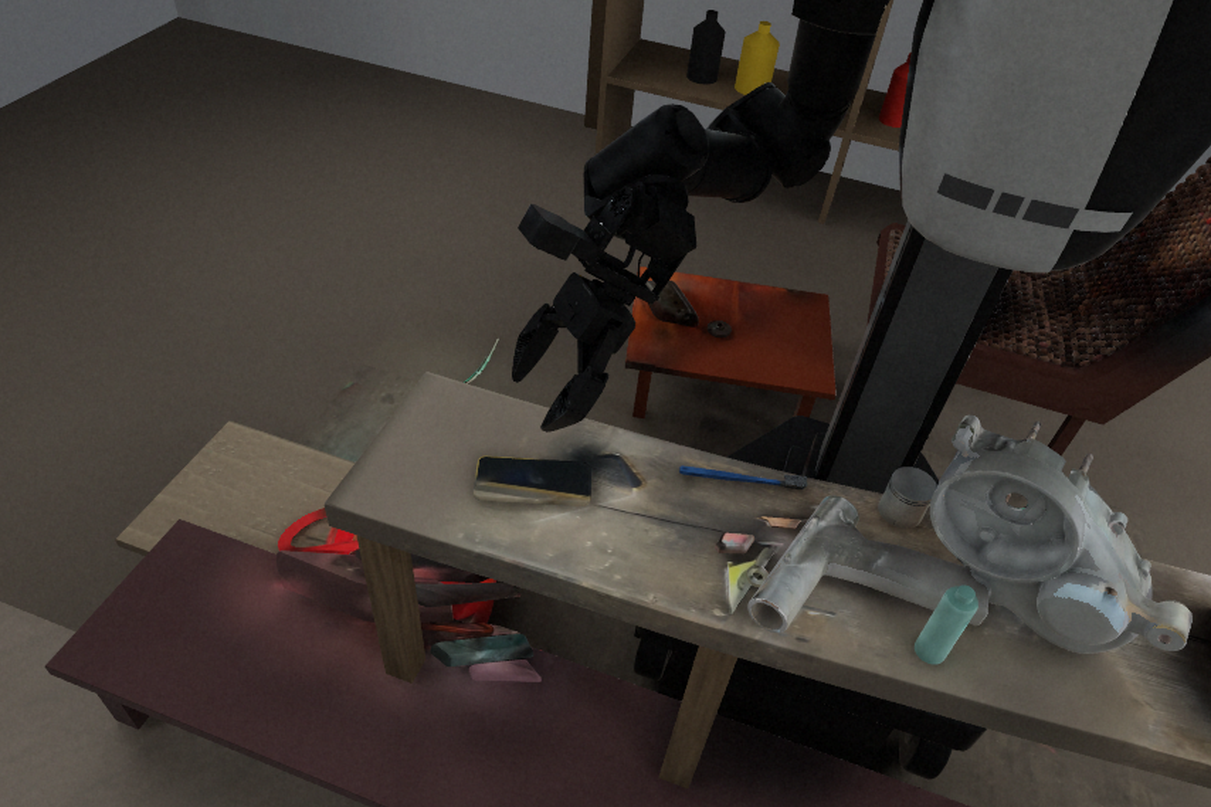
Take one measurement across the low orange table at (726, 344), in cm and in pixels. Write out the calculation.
True span: about 51.0 cm
Endpoints: (628, 345), (832, 343)
Span in the image = sqrt((832 - 628)^2 + (345 - 343)^2) = 204 px
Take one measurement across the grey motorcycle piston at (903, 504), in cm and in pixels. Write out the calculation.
True span: about 8.1 cm
Endpoints: (894, 525), (920, 469)
Span in the image = sqrt((920 - 894)^2 + (525 - 469)^2) = 62 px
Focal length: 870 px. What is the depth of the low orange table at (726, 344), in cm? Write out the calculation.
Distance = focal length * true span / span in the image = 870 * 51.0 / 204 = 217.5 cm
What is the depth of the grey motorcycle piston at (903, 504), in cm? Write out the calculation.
Distance = focal length * true span / span in the image = 870 * 8.1 / 62 = 113.7 cm
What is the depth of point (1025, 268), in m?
0.921
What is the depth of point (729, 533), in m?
1.085
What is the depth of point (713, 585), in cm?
104.8
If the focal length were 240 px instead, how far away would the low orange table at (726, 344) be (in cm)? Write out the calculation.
Distance = focal length * true span / span in the image = 240 * 51.0 / 204 = 60.0 cm
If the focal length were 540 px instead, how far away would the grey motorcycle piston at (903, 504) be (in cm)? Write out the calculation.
Distance = focal length * true span / span in the image = 540 * 8.1 / 62 = 70.5 cm
